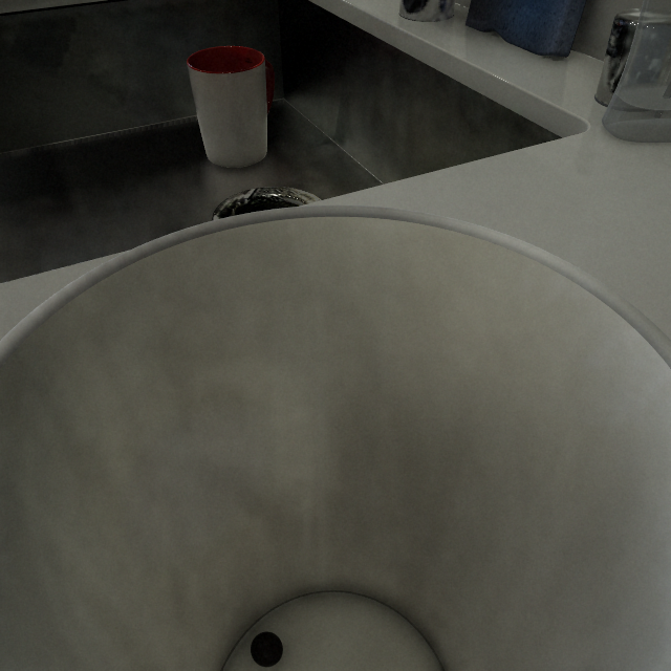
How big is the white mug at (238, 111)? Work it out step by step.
Physical span: about 13.7 cm
Opposite edges: (225, 46), (249, 165)
Span in pixels = sqrt((249 - 225)^2 + (165 - 46)^2) = 121 px
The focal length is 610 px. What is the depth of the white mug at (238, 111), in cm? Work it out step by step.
Distance from the camera = focal length * physical span / span in pixels = 610 * 13.7 / 121 = 69.1 cm
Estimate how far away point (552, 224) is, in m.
0.31
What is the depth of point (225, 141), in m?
0.70
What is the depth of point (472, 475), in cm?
12.0
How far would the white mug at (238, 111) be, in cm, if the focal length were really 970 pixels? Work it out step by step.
Distance from the camera = focal length * physical span / span in pixels = 970 * 13.7 / 121 = 109.8 cm
